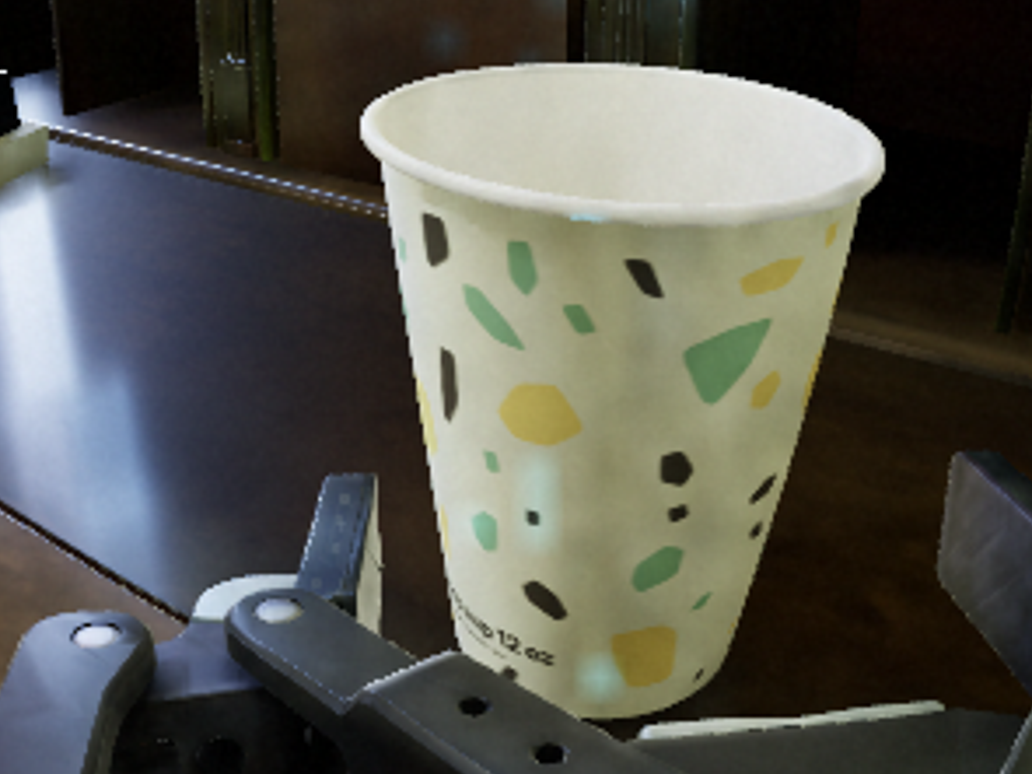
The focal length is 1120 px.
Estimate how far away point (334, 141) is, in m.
0.495
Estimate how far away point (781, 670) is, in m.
0.213
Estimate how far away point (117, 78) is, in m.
0.636
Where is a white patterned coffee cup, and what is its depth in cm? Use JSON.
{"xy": [683, 337], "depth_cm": 16.0}
